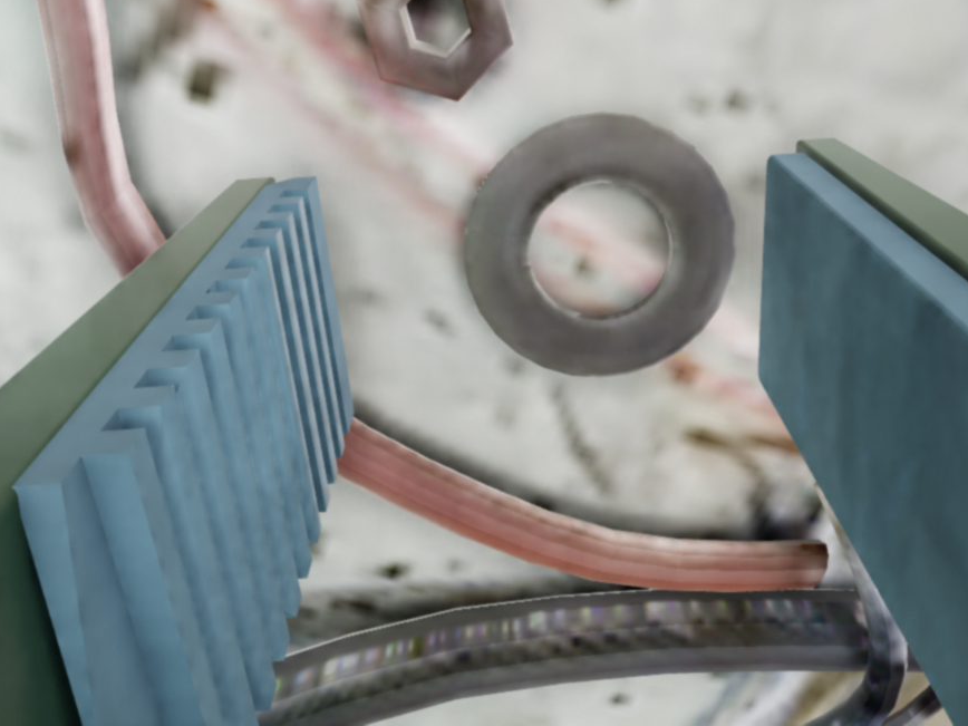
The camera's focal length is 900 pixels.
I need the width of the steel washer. Somewhere near 2.9 cm.
